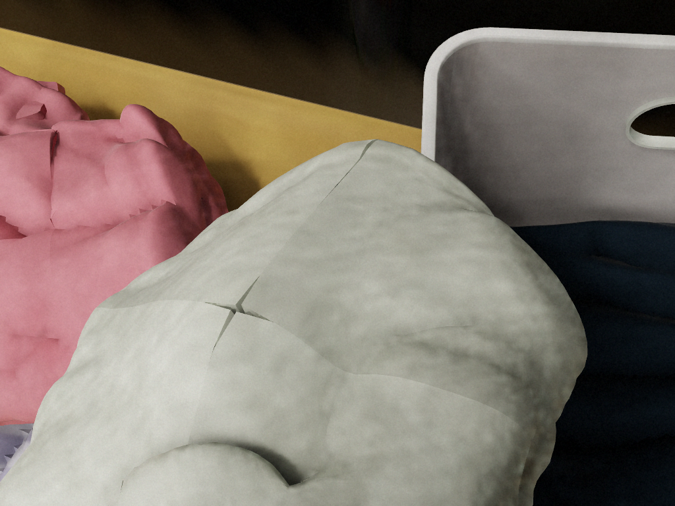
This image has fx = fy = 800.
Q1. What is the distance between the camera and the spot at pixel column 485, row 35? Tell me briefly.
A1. That's 31.0 centimetres.

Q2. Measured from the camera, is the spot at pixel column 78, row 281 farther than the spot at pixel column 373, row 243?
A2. Yes

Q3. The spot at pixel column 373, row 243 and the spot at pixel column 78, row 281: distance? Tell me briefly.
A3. Straight line: 17.7 centimetres.

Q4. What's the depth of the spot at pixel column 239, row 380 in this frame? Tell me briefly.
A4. Close to 16.4 centimetres.

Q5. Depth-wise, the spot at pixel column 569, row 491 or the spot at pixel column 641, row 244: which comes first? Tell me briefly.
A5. Going with the spot at pixel column 569, row 491.

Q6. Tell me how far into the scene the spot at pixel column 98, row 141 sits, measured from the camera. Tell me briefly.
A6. The camera is 38.3 centimetres from the spot at pixel column 98, row 141.

